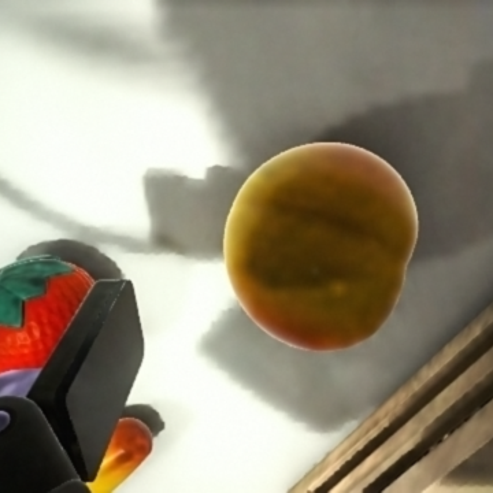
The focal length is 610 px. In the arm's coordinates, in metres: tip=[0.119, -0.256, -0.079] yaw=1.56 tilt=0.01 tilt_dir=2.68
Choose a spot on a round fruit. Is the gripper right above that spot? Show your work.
Round fruit: at (322, 207)
Spot straight below the gripper: (326, 266)
Offset right in the picture ≈ -0.001 m
Offset up in the picture ≈ 0.011 m
Picture right, in the arm's axes = (cos(yaw), sin(yaw)) = (cos(1.56), sin(1.56)) = (0.011, 1.000)
Picture up, in the arm's axes = (-sin(yaw), cos(yaw)) = (-1.000, 0.011)
Move = offset right × picture right + offset up × picture up = -0.001 × (0.011, 1.000) + 0.011 × (-1.000, 0.011) = (-0.011, -0.001) m
New position = tip + move = (0.119, -0.256) + (-0.011, -0.001) = (0.108, -0.257) m
Length of the move = √((-0.011)² + (-0.001)²) = 0.011 m
Lined up (within 0.02 m)? 0.011 < 0.02, so yes
